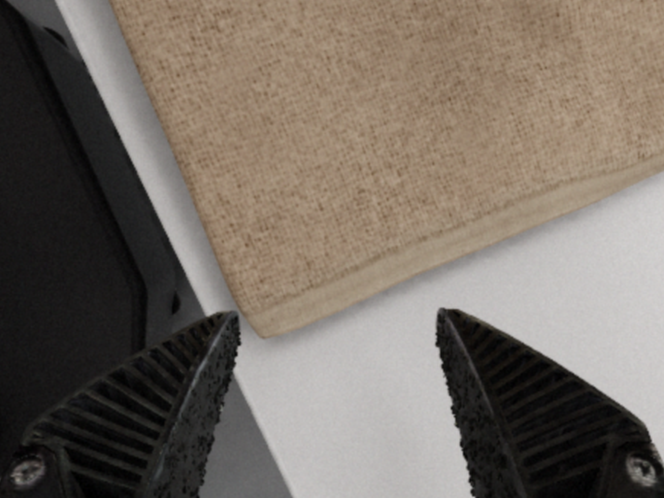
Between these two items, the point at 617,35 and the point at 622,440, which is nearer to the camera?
the point at 622,440

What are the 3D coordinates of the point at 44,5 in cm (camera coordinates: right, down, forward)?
(-46.4, -39.5, 93.3)

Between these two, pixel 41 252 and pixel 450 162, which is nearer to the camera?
pixel 450 162

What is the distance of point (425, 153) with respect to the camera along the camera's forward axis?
0.715ft

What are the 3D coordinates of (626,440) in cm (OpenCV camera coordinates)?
(5.3, 3.4, 10.0)

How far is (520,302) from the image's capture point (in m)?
0.235

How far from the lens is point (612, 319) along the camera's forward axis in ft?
0.788

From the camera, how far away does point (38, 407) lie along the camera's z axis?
0.666m

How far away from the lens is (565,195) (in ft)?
0.738

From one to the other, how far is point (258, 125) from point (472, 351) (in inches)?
4.90

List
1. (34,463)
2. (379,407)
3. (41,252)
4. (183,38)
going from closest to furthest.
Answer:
(34,463) → (183,38) → (379,407) → (41,252)

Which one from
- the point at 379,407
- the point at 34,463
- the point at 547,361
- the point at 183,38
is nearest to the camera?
the point at 34,463

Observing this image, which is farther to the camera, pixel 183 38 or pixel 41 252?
pixel 41 252

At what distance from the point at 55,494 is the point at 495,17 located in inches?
8.18

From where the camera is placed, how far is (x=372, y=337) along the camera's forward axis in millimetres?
229

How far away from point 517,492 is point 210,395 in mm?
67

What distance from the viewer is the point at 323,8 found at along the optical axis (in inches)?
8.25

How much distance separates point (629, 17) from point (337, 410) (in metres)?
0.193

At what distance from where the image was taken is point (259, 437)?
3.342ft

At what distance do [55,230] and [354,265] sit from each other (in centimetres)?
54.4

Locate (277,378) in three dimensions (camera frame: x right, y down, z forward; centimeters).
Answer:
(-2.1, 5.2, 22.6)

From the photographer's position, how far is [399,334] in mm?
230

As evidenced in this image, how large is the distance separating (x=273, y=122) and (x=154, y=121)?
4.5 cm
